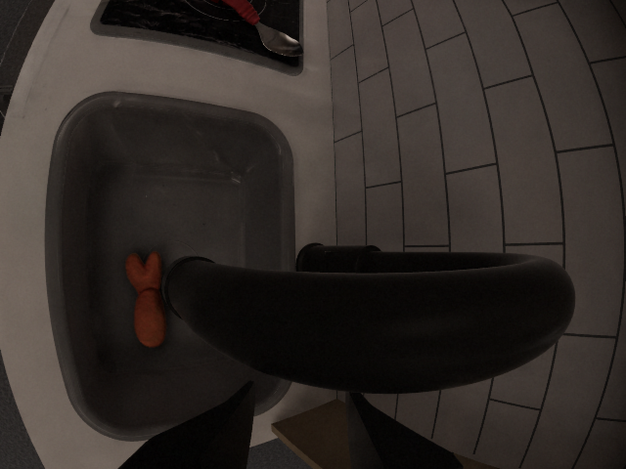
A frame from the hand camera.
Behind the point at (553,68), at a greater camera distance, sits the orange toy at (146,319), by 8.7 centimetres.
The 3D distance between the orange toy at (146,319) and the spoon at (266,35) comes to 26.3 centimetres.
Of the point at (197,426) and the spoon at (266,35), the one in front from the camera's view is the point at (197,426).
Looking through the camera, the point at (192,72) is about 17.7 centimetres away.
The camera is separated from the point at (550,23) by 9.4 centimetres.
